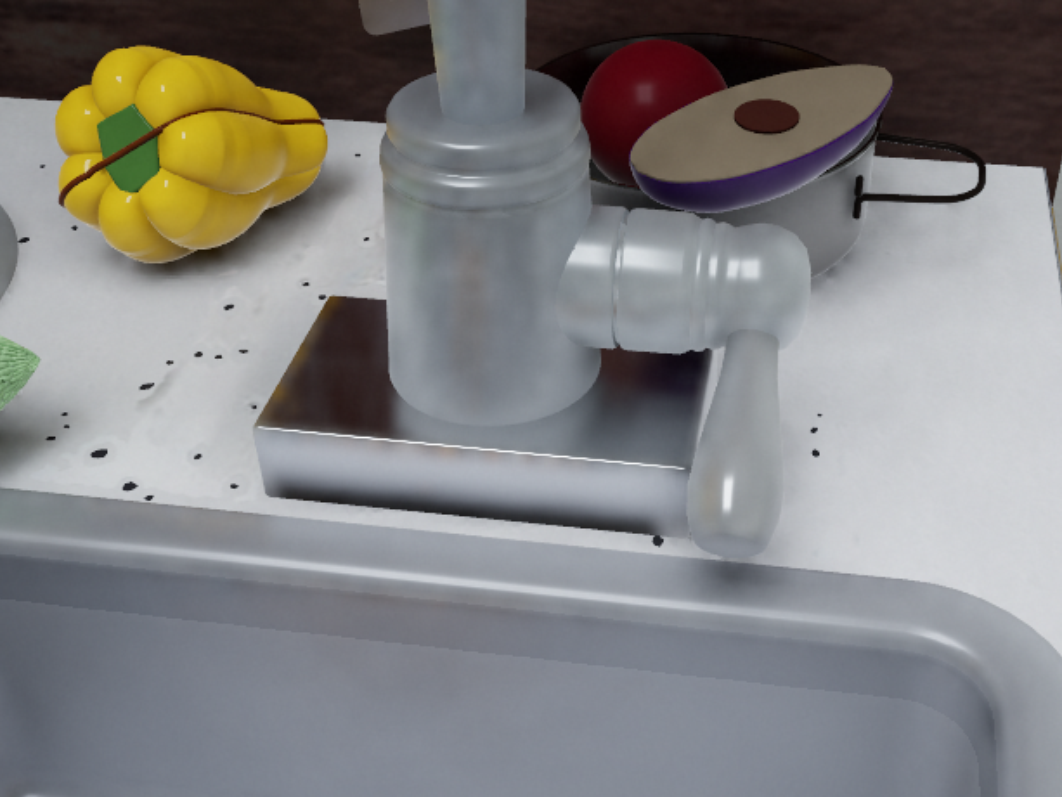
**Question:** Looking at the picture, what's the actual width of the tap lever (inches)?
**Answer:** 0.6 inches

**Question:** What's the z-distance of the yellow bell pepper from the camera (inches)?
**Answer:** 12.7 inches

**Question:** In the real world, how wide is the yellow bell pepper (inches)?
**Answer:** 2.1 inches

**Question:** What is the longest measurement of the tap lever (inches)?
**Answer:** 1.6 inches

